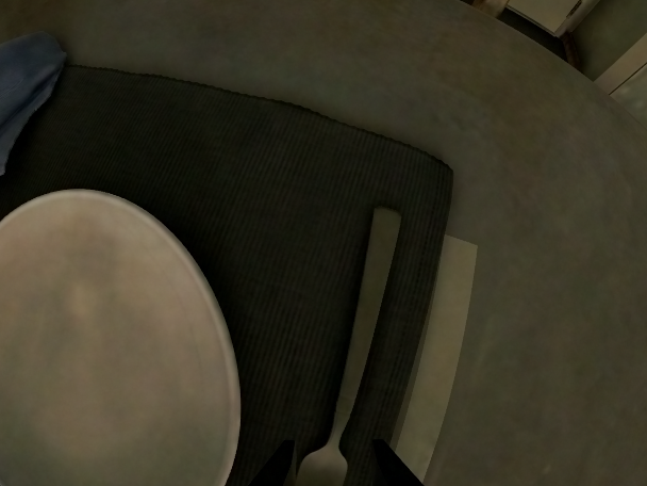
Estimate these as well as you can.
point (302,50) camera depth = 21.4 cm
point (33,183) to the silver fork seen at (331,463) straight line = 25.1 cm
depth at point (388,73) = 21.8 cm
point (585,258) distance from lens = 20.2 cm
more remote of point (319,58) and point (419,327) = Point (319,58)
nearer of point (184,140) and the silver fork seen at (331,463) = The silver fork seen at (331,463)
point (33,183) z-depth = 16.3 cm
